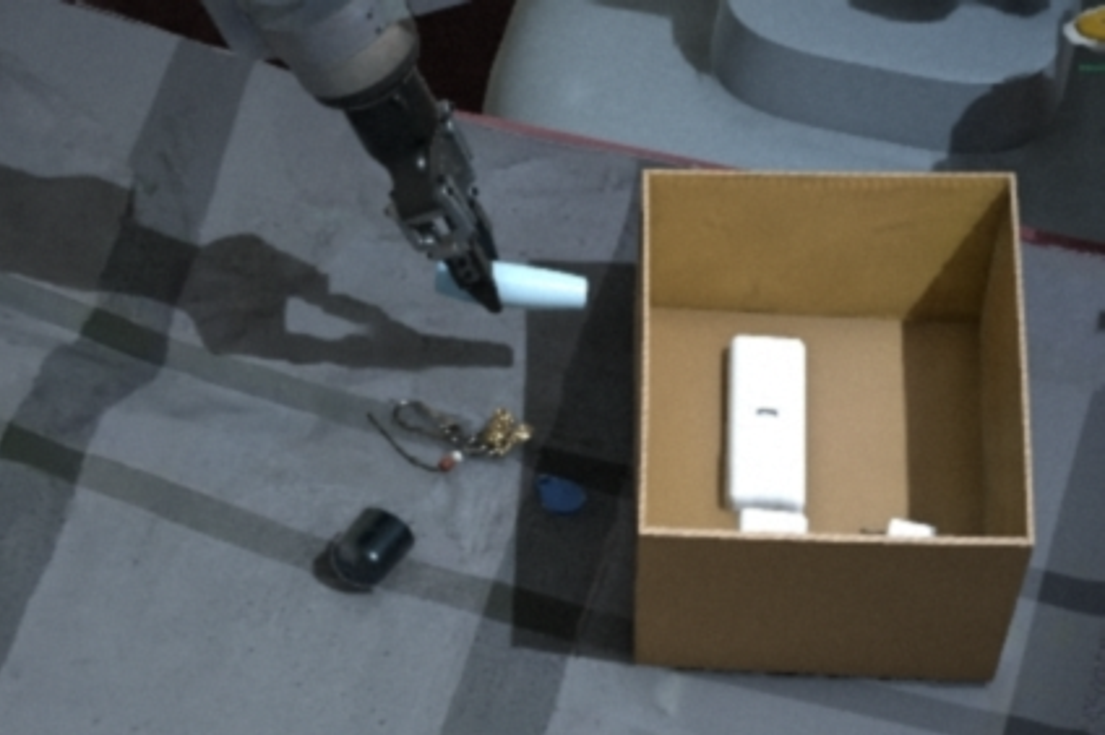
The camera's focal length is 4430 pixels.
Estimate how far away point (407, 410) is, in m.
2.67
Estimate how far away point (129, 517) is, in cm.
258.2
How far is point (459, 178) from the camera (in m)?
2.59
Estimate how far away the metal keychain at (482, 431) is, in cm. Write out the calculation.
True span ≈ 8.0 cm
Edges: (399, 424), (531, 436)
Apparent span = √((531 - 399)² + (436 - 424)²) = 133 px
Distance = focal length × true span / apparent span = 4430 × 8.0 / 133 = 266.5 cm
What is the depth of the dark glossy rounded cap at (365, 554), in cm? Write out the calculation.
True span ≈ 4.9 cm
Edges: (344, 579), (398, 516)
Apparent span = √((398 - 344)² + (579 - 516)²) = 83 px
Distance = focal length × true span / apparent span = 4430 × 4.9 / 83 = 261.5 cm
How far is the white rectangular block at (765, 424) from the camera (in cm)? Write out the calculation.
True span ≈ 4.6 cm
Edges: (727, 424), (805, 424)
Apparent span = 805 - 727 = 78 px
Distance = focal length × true span / apparent span = 4430 × 4.6 / 78 = 261.3 cm
